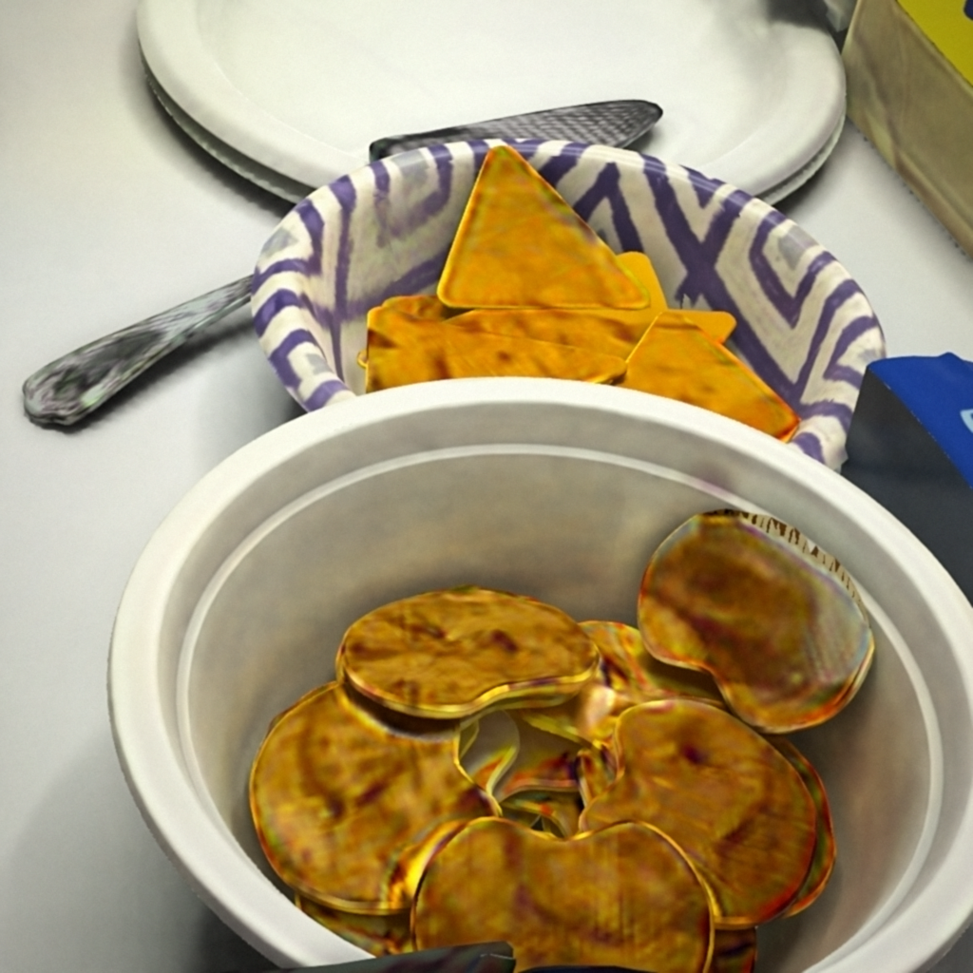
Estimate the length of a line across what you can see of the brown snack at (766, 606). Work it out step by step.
True size ≈ 3.1 cm
Opposite edges: (713, 680), (809, 550)
Size in the image = sqrt((809 - 713)^2 + (680 - 550)^2) = 162 px
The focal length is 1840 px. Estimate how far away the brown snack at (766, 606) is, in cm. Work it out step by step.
Depth = focal length * true size / size in the image = 1840 * 3.1 / 162 = 35.2 cm
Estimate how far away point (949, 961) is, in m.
0.351
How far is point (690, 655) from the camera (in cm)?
36.0
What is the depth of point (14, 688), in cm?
37.7
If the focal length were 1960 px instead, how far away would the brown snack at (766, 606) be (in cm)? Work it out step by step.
Depth = focal length * true size / size in the image = 1960 * 3.1 / 162 = 37.5 cm
